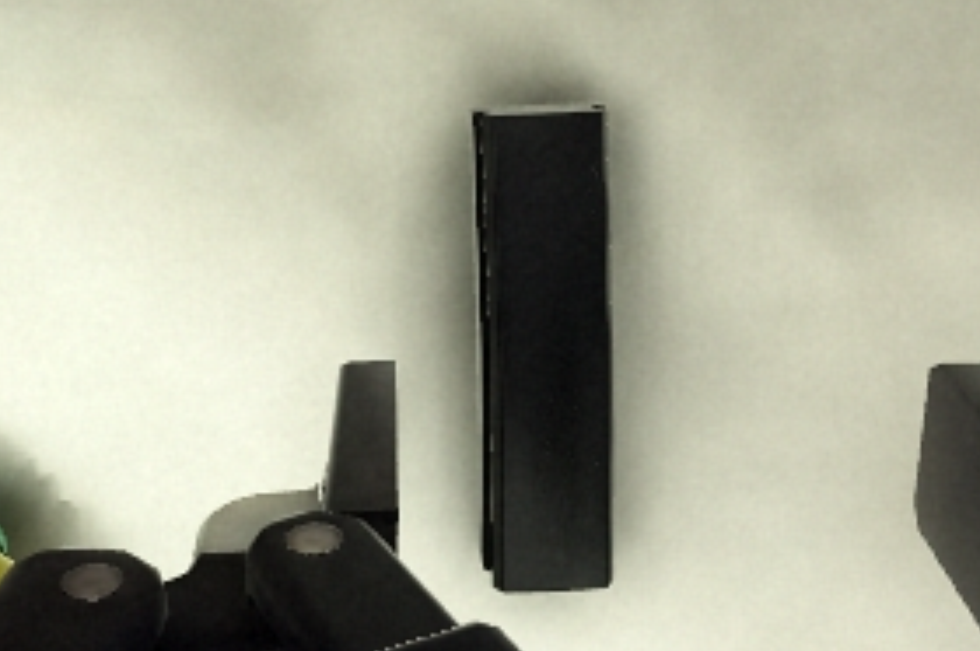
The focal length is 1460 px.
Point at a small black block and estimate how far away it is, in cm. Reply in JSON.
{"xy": [547, 386], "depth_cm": 20.1}
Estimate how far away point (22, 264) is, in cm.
21.7
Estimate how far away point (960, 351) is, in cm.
21.7
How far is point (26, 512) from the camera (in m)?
0.224
